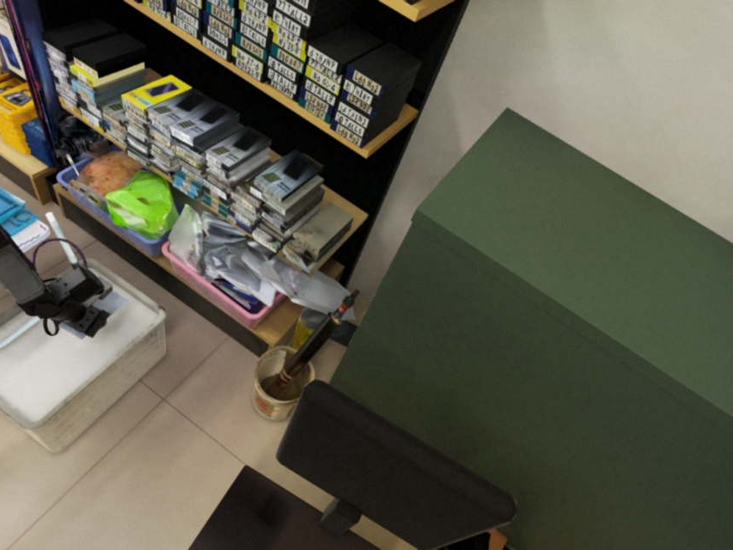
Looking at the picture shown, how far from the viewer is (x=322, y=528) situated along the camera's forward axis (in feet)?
3.188

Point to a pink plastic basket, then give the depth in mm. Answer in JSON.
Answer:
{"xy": [186, 273], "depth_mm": 1453}

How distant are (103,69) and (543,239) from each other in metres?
1.230

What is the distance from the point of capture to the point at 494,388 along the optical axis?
3.177 feet

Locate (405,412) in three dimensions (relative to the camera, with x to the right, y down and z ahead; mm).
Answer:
(101, 360, 1217)

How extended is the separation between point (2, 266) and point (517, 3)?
1.119m

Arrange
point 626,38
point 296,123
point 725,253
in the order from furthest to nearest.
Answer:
point 296,123, point 725,253, point 626,38

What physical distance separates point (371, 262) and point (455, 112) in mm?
665

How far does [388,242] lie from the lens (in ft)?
5.233

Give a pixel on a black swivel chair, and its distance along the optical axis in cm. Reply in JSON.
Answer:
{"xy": [363, 442], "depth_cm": 66.7}

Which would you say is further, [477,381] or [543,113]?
[543,113]

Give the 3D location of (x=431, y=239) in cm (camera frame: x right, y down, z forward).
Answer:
(11.4, -6.2, 81.5)

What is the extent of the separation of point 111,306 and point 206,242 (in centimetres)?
33.2

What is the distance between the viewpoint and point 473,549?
125.2 cm

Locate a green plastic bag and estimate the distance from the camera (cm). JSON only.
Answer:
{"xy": [129, 207], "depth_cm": 136.1}

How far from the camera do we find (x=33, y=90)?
4.513 ft

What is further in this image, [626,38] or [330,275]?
[330,275]

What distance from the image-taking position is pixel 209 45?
109.2 cm

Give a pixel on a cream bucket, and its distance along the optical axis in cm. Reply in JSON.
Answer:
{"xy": [281, 397], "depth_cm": 152.9}

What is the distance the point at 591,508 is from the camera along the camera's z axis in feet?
3.412

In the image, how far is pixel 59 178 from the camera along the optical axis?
146.5 cm
